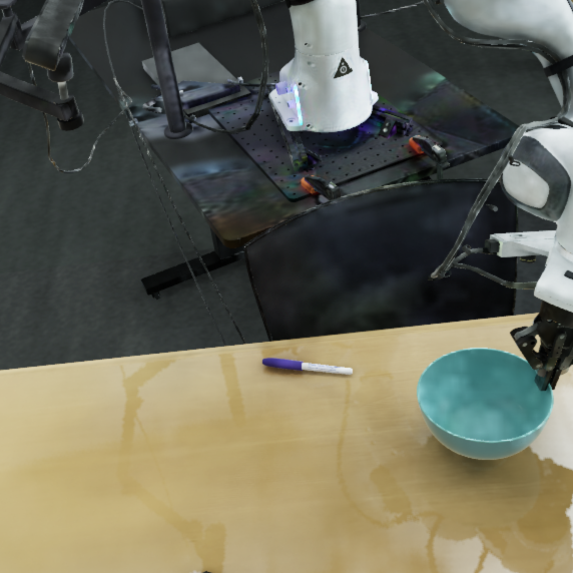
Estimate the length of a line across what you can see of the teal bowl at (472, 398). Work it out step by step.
Actual size ≈ 17.2 cm
Edge pixels: (439, 357), (527, 446)
Size in pixels = √((527 - 439)² + (446 - 357)²) = 125 px
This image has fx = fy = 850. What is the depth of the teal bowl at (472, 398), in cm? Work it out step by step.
Distance from the camera = focal length × actual size / size in pixels = 850 × 17.2 / 125 = 117.0 cm
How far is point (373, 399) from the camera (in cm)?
125.2
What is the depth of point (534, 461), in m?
1.129
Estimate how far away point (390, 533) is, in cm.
108.2
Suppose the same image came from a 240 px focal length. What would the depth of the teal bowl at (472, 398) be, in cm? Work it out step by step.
Distance from the camera = focal length × actual size / size in pixels = 240 × 17.2 / 125 = 33.0 cm
